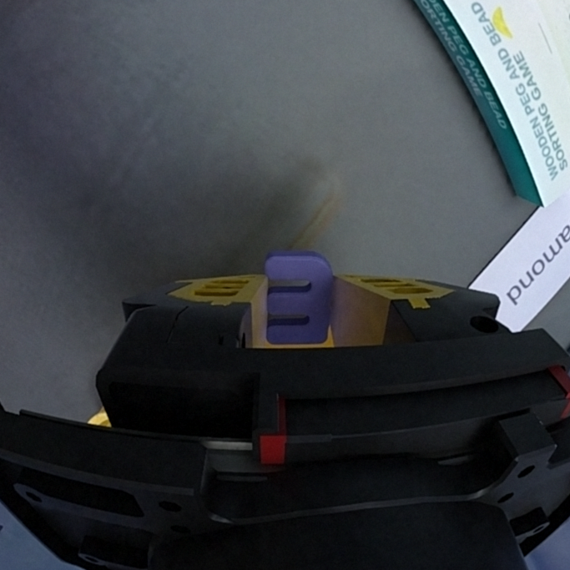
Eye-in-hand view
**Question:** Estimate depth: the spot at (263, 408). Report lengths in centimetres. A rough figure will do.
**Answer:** Its depth is about 4 cm.

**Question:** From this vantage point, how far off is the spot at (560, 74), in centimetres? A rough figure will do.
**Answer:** The depth is 14 cm.

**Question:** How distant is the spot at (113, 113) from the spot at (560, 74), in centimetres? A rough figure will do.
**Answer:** Just about 25 cm.

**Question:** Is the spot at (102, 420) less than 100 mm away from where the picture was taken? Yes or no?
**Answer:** no

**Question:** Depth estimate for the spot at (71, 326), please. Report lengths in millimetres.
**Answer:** The spot at (71, 326) sits about 239 mm away.

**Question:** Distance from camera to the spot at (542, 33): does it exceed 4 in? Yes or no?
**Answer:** yes

